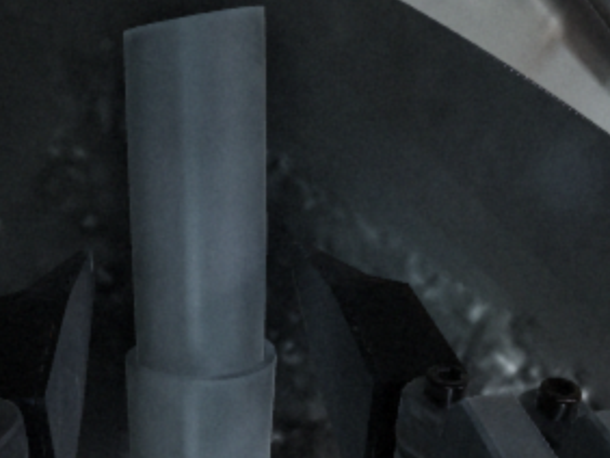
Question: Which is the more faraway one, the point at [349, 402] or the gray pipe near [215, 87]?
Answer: the gray pipe near [215, 87]

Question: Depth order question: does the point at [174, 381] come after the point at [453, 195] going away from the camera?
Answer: no

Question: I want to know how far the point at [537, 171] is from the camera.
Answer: 6.4 inches

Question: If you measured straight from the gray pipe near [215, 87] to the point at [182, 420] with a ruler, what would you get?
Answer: 2.4 inches

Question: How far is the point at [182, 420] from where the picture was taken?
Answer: 5.1 inches

